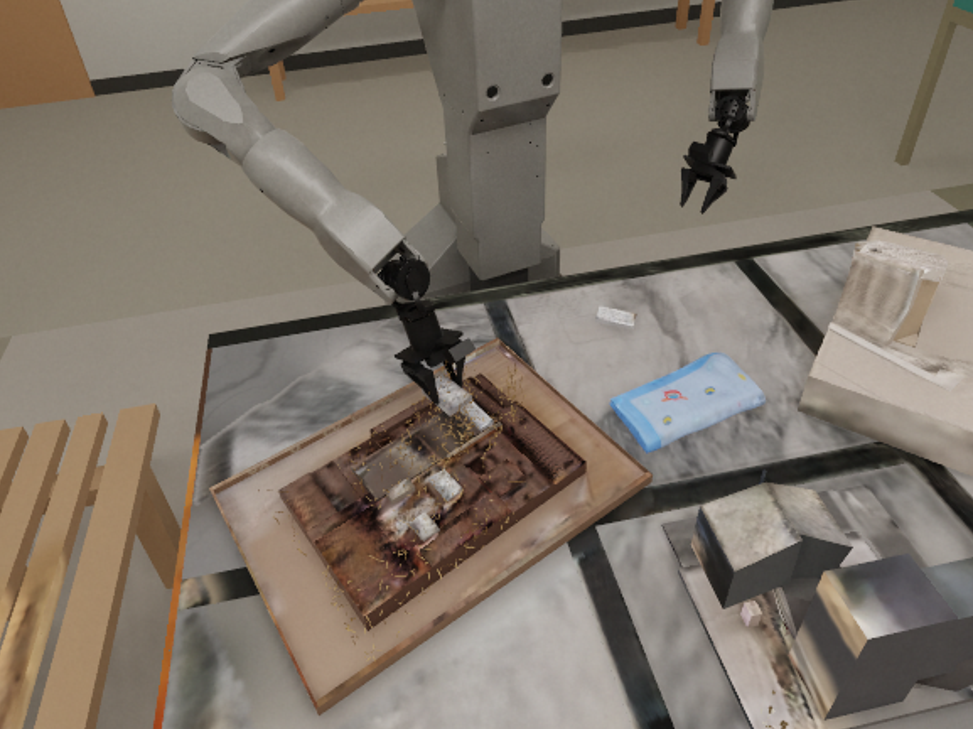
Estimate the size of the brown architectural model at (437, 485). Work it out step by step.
Physical span ~ 43.5 cm
Edge pixels: (322, 561), (537, 419)
Apparent span = sqrt((537 - 322)**2 + (561 - 419)**2) = 258 px
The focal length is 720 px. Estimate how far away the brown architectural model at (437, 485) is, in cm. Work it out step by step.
Depth = focal length * physical span / apparent span = 720 * 43.5 / 258 = 121.4 cm
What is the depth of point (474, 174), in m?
1.559
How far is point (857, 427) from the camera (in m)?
1.262
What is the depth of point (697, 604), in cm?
103.0
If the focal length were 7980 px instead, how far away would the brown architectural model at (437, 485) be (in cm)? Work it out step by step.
Depth = focal length * physical span / apparent span = 7980 * 43.5 / 258 = 1345.5 cm
